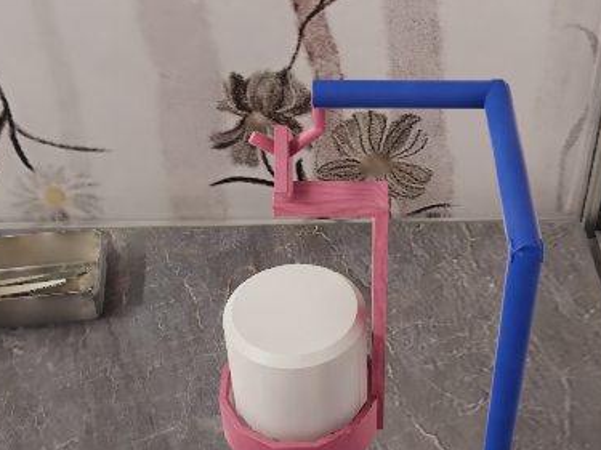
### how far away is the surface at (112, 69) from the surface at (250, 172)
~14.6 cm

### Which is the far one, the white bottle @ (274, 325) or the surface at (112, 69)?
The surface at (112, 69)

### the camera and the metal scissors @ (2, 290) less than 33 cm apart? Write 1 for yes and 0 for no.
0

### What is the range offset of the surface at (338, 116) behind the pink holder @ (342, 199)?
~42.6 cm

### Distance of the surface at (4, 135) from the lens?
~82.7 cm

